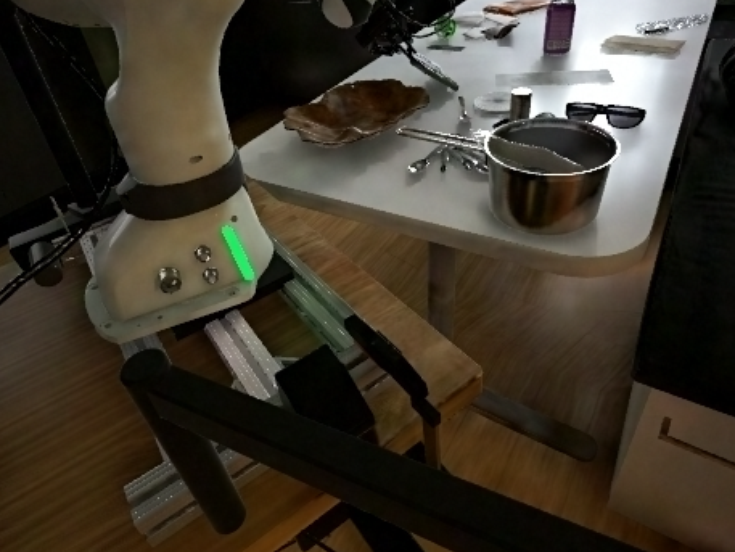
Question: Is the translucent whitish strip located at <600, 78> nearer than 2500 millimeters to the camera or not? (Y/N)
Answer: Y

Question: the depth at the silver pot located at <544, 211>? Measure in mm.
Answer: Looks like 652 millimeters.

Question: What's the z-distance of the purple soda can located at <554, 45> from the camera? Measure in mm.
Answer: Somewhere near 1200 millimeters.

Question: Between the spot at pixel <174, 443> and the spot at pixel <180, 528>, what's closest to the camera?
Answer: Looks like the spot at pixel <174, 443>.

